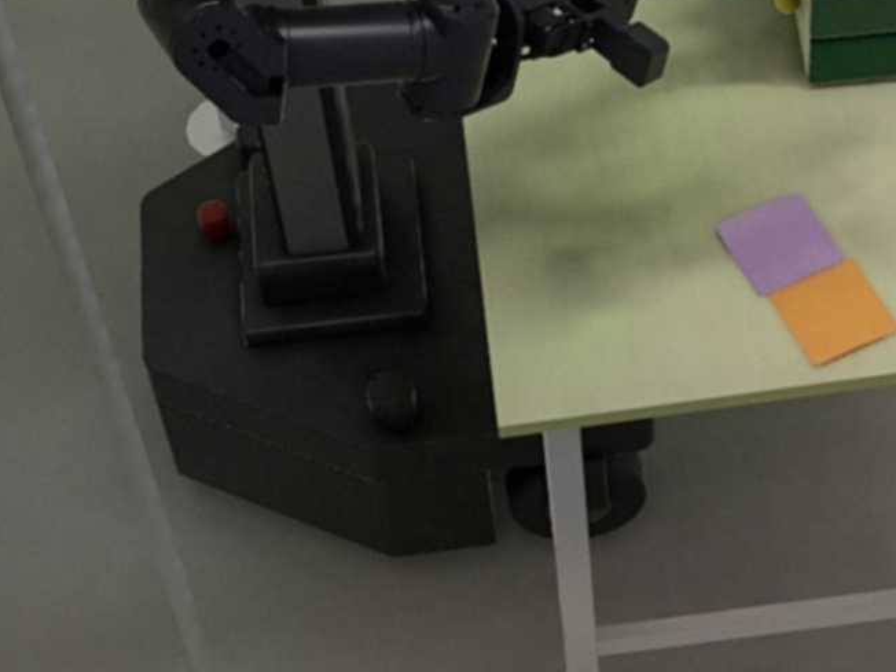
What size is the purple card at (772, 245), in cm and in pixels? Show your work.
Physical size ≈ 9.9 cm
Edges: (736, 262), (821, 224)
Size in the image = √((821 - 736)² + (262 - 224)²) = 93 px
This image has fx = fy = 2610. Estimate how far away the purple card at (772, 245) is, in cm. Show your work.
Distance = focal length × physical size / size in the image = 2610 × 9.9 / 93 = 277.8 cm
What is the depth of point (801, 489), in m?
3.329
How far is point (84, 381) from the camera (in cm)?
346.0
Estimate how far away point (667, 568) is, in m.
3.263
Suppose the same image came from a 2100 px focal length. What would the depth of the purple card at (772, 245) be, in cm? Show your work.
Distance = focal length × physical size / size in the image = 2100 × 9.9 / 93 = 223.5 cm
